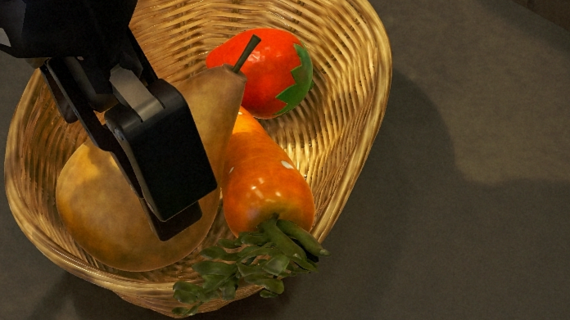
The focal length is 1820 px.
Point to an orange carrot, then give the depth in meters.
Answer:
(251,169), 0.793 meters

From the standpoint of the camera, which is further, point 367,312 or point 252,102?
point 252,102

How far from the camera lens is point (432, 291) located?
2.709ft

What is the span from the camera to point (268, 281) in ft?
2.364

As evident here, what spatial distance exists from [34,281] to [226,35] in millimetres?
167

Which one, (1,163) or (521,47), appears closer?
(1,163)

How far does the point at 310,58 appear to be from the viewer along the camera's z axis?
35.45 inches

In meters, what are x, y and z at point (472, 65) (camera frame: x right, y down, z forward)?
(0.096, -0.048, 0.931)

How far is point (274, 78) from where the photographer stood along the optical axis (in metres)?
0.862

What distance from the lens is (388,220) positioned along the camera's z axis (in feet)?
2.808

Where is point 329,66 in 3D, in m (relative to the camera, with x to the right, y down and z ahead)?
(0.022, -0.046, 0.890)

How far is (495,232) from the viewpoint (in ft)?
2.794

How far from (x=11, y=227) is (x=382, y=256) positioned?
0.173m

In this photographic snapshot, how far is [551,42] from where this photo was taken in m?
0.945

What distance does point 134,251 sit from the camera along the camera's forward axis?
2.594ft

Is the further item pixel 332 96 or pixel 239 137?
pixel 332 96

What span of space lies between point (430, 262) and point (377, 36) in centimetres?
11.0

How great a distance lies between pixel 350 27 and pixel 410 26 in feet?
0.262
